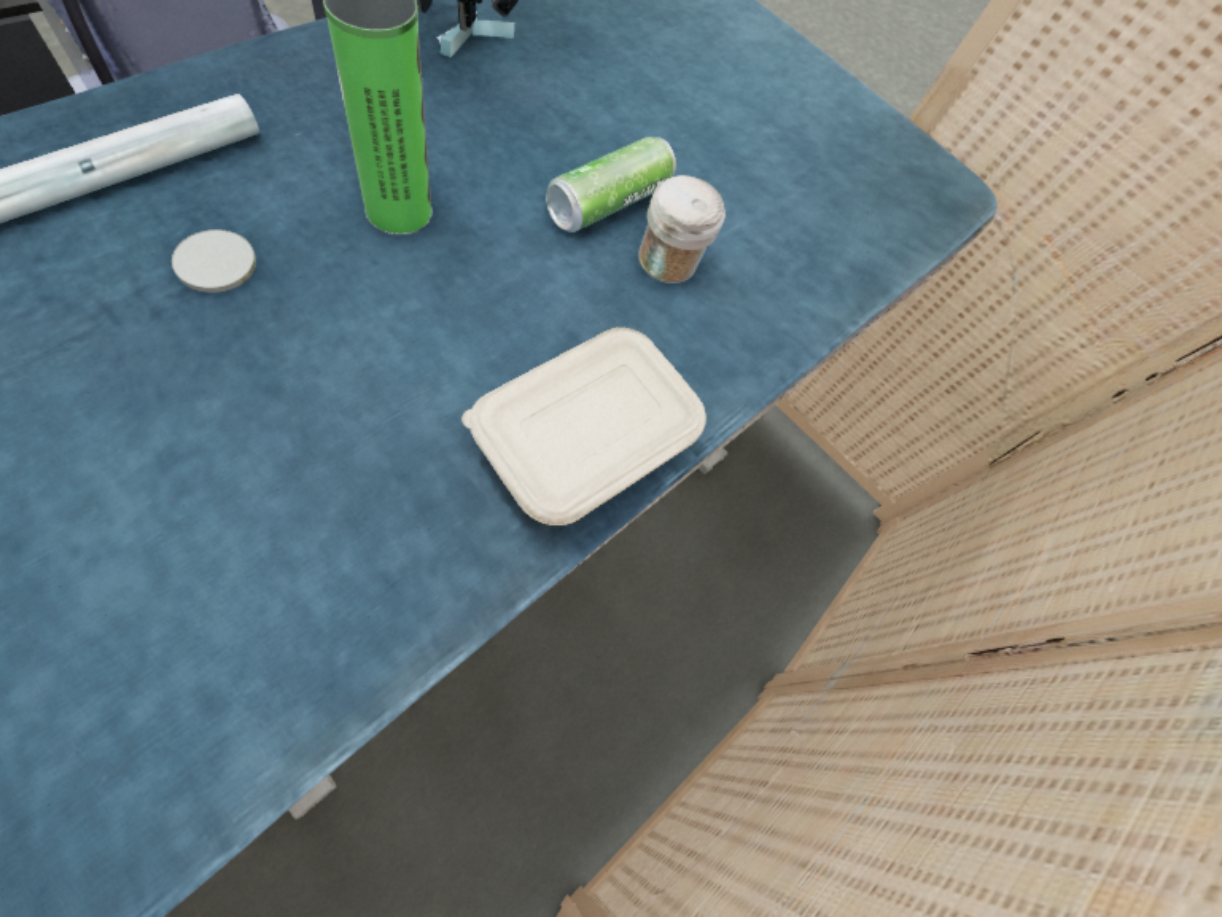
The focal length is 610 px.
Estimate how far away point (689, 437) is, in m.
0.515
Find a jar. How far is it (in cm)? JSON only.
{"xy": [664, 263], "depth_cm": 63.3}
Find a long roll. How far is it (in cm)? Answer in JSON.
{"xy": [110, 163], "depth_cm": 57.0}
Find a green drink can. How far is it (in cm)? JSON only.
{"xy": [573, 199], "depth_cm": 61.9}
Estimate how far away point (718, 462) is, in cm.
139.1
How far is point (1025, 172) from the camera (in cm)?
82.9
